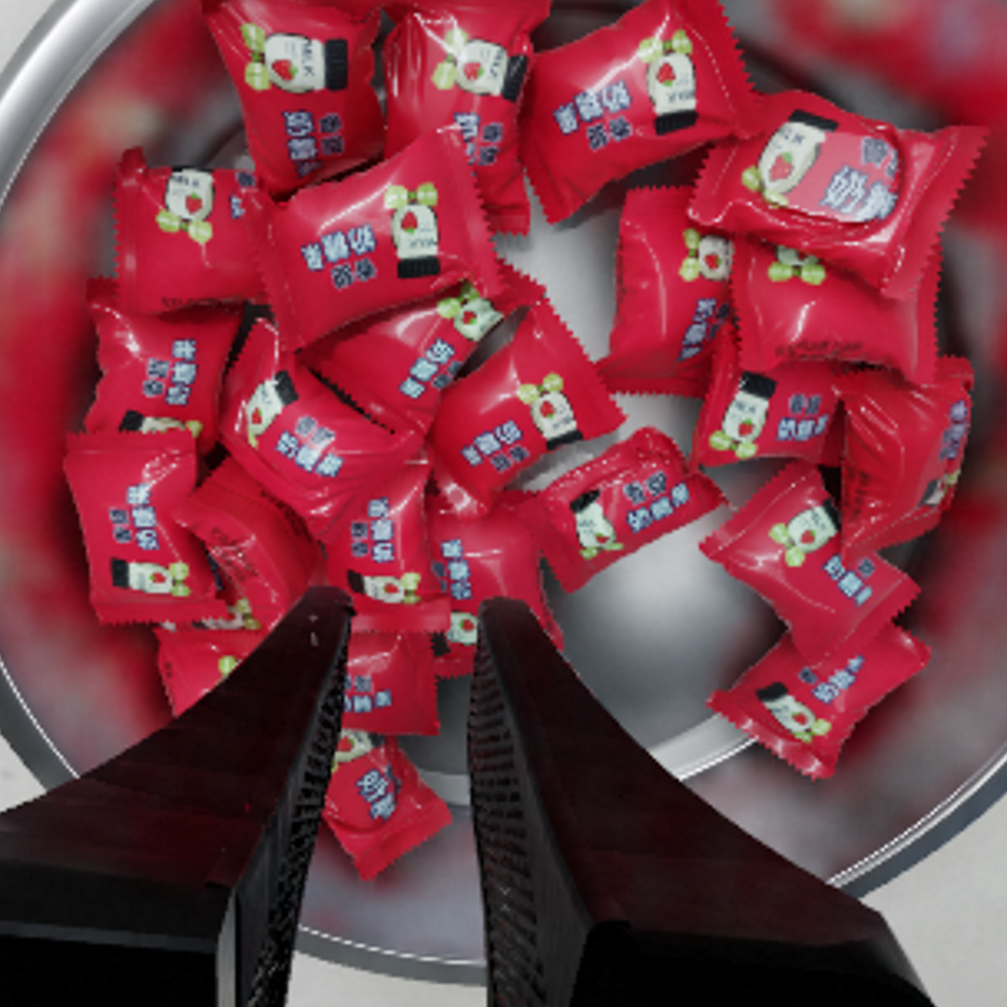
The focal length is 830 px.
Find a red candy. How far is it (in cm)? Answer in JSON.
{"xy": [154, 564], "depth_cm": 16.9}
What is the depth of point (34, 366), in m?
0.156
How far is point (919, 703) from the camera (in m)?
0.185
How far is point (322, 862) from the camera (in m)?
0.199
